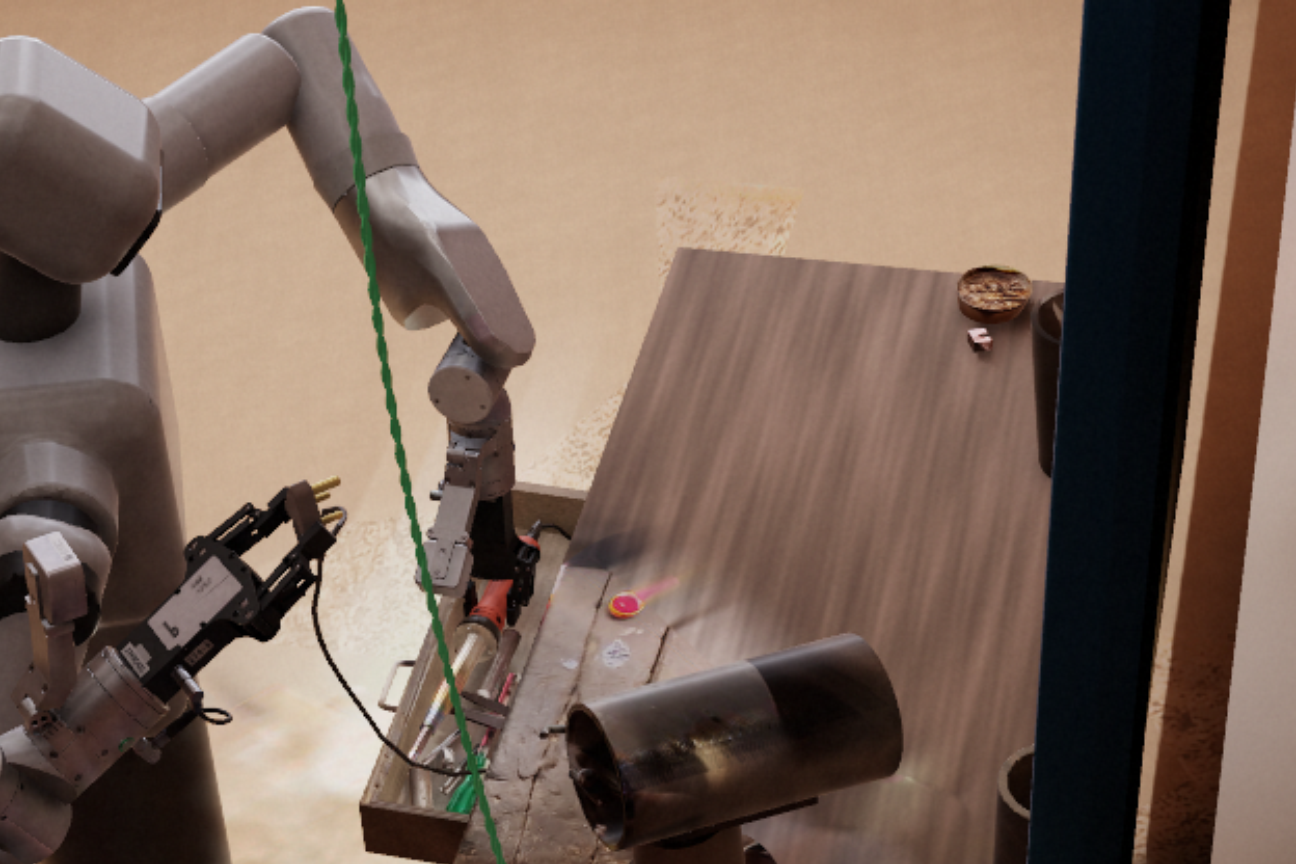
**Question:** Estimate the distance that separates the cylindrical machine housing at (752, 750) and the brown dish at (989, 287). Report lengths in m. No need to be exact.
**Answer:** 0.9 m.

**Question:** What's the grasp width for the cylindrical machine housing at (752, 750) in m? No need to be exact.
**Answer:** 0.1 m.

